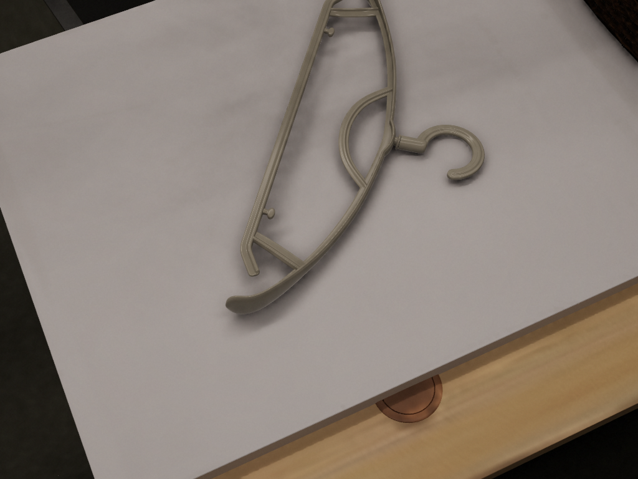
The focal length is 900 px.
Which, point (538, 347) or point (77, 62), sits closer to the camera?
point (538, 347)

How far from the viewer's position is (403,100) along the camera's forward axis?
0.88 meters

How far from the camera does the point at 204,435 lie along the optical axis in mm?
708

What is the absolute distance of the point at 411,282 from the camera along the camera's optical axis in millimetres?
772

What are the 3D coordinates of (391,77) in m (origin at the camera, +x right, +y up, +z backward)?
(0.070, 0.157, -0.875)

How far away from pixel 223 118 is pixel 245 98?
0.03 m

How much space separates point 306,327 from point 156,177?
0.688 feet

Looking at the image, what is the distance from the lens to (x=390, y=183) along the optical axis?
826mm

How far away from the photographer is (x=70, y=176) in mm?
843

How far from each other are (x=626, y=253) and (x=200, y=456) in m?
0.40

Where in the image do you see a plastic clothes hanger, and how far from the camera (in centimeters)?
[291, 278], 75.4 centimeters

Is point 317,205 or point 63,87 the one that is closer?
point 317,205

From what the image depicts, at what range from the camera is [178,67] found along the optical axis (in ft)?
2.98

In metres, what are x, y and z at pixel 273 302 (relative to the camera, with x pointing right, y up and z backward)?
(-0.039, -0.053, -0.767)

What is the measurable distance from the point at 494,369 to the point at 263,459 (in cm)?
20.2

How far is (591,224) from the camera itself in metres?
0.80

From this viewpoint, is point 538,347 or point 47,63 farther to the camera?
point 47,63

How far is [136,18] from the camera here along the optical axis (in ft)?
3.10
